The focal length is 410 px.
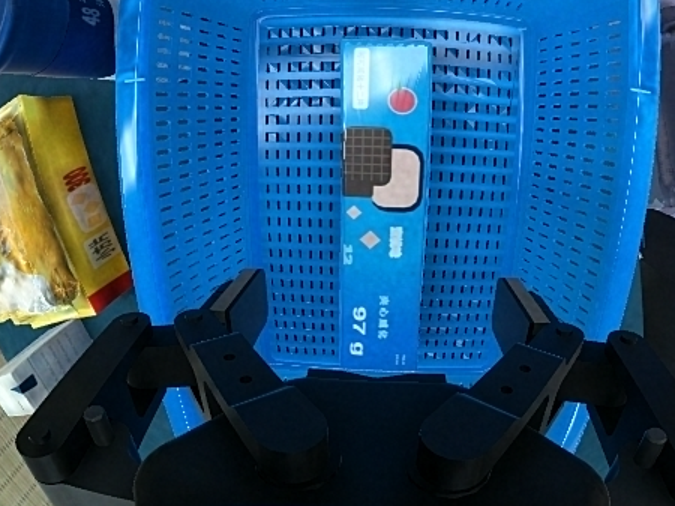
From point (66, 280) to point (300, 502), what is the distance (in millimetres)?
270

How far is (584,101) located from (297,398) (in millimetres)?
215

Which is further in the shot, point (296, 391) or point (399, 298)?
point (399, 298)

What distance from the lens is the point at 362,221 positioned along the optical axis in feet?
0.791

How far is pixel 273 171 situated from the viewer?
0.282 metres

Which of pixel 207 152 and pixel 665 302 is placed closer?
pixel 207 152

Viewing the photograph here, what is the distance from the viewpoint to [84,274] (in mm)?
274

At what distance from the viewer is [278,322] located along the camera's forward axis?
0.323m

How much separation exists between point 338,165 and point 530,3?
169 mm

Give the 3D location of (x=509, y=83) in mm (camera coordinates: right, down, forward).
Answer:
(114, -114, 242)

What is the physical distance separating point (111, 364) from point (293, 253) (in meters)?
0.218

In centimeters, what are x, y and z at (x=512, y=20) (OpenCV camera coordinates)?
(11.5, -15.6, 22.6)

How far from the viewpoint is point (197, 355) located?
8.3 cm

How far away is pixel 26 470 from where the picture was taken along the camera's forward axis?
0.723m

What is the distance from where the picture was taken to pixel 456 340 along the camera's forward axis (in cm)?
31.0

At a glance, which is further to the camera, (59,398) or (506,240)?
(506,240)

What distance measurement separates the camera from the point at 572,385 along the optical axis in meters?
0.095
